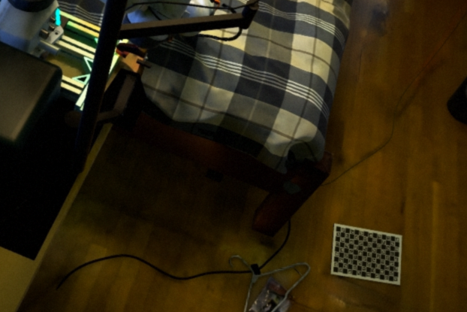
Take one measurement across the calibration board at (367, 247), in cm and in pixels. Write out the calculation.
True size ≈ 19.9 cm
Edge pixels: (362, 279), (370, 230)
Apparent size = √((370 − 362)² + (279 − 230)²) = 50 px
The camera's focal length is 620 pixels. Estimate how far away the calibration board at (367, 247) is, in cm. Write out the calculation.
Distance from the camera = focal length × true size / apparent size = 620 × 19.9 / 50 = 246.8 cm
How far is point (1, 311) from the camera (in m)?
1.281
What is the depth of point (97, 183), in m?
2.323
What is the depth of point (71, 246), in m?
2.166
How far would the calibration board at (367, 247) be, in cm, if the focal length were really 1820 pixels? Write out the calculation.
Distance from the camera = focal length × true size / apparent size = 1820 × 19.9 / 50 = 724.4 cm
